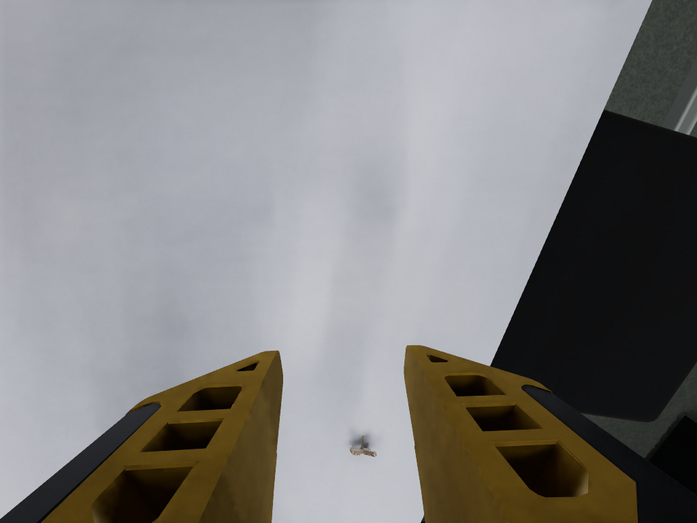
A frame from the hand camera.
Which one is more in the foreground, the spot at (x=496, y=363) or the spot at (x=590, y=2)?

spot at (x=590, y=2)

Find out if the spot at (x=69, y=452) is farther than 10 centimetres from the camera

yes

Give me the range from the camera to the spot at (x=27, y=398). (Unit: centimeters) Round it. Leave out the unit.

16

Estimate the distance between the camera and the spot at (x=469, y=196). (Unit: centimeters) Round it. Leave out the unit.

14

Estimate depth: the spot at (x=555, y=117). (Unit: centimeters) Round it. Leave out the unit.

13

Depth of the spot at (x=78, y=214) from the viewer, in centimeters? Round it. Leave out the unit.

13

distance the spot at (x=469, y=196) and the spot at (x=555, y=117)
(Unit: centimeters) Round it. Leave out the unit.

5

